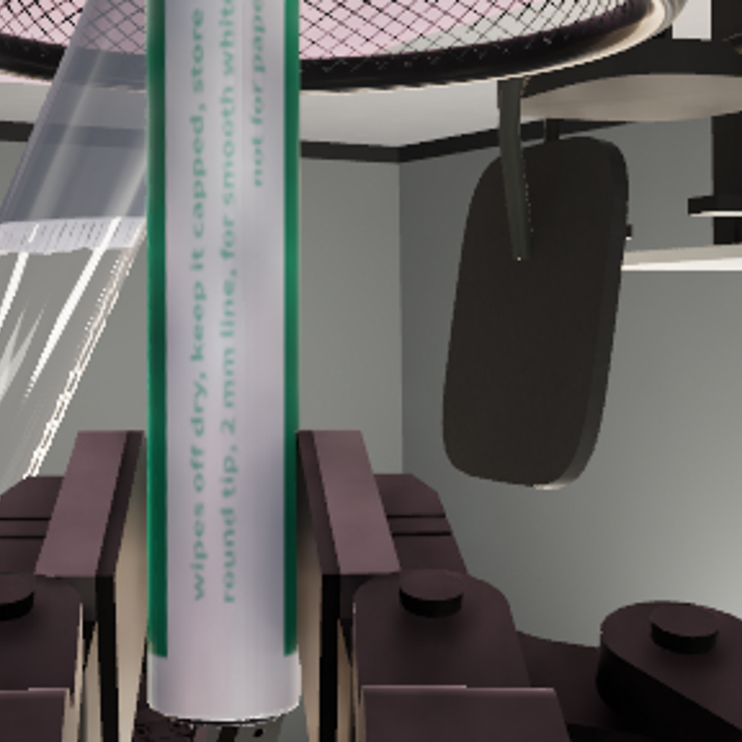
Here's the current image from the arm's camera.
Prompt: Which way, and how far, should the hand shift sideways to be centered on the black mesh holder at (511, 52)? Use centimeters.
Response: right by 4 centimeters

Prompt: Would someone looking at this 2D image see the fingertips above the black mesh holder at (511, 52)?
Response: no

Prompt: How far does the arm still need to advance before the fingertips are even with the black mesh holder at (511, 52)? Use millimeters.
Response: about 63 millimeters

